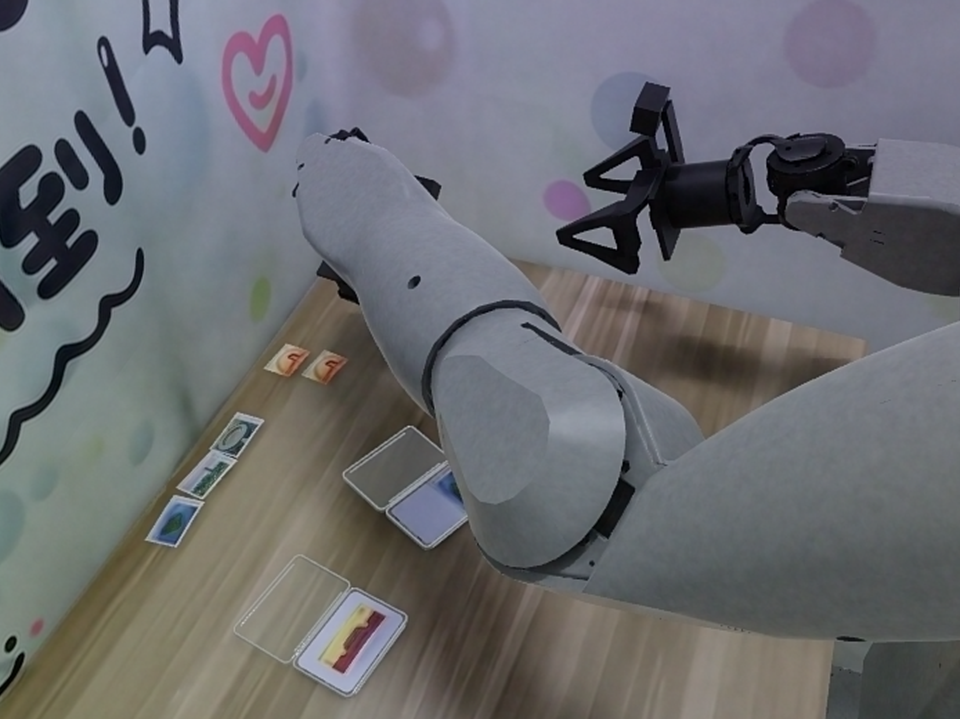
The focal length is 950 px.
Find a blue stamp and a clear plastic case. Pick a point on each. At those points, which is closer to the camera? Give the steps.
Blue stamp: pixel (179, 512), depth ≈ 84.1 cm
Clear plastic case: pixel (284, 635), depth ≈ 75.8 cm
Compare the depths: 75.8 < 84.1
Closer to the camera: clear plastic case
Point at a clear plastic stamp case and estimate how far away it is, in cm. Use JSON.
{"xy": [379, 477], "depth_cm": 86.7}
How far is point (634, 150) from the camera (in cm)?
89.1
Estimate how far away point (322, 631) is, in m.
0.758
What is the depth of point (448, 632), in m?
0.764
